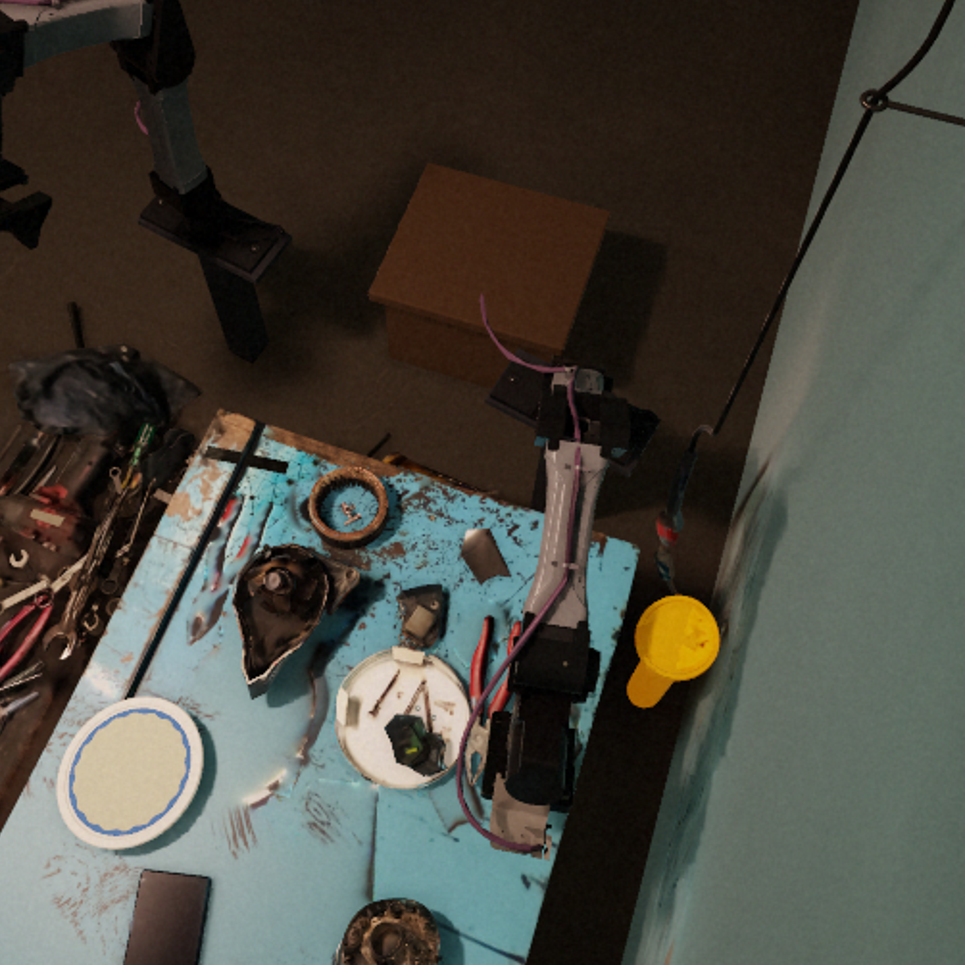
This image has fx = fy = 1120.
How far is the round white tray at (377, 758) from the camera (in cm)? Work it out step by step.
Real size ≈ 16.4 cm
Edges: (379, 786), (418, 651)
Size in the image = √((418 − 379)² + (786 − 651)²) = 141 px
Depth = focal length × real size ÷ size in the image = 1120 × 16.4 ÷ 141 = 130.3 cm
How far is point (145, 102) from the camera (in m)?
1.440
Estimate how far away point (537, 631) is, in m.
1.078
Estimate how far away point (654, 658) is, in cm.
147.1
